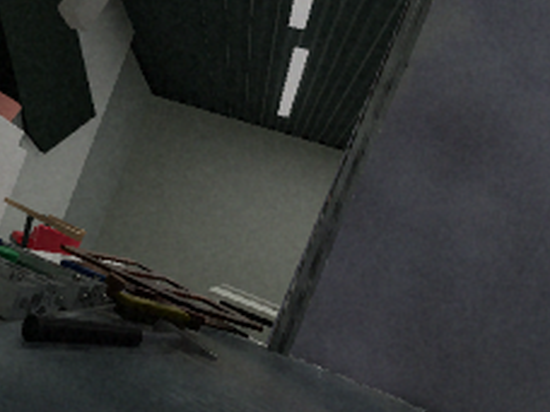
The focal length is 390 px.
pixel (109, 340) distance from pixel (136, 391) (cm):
7.0
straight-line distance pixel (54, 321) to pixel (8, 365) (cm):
5.7
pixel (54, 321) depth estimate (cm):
23.0
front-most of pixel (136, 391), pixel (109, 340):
pixel (136, 391)
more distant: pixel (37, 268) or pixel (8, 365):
pixel (37, 268)
